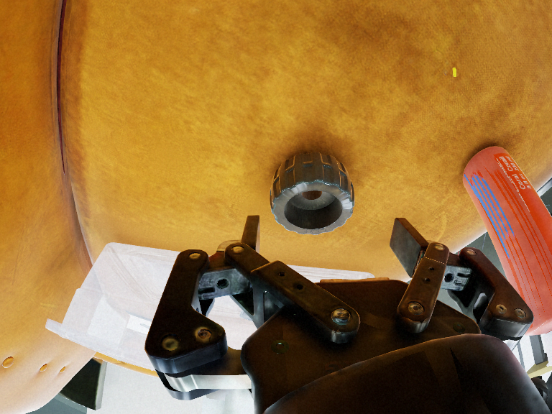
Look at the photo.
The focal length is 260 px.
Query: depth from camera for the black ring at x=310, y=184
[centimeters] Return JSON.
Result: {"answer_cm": 16}
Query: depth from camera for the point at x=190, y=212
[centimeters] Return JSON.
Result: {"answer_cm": 23}
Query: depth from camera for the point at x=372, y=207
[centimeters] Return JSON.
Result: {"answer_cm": 22}
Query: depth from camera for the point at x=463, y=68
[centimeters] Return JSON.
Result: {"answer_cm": 12}
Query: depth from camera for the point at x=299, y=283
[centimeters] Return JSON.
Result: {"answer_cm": 8}
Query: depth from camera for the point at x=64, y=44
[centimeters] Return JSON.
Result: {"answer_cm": 12}
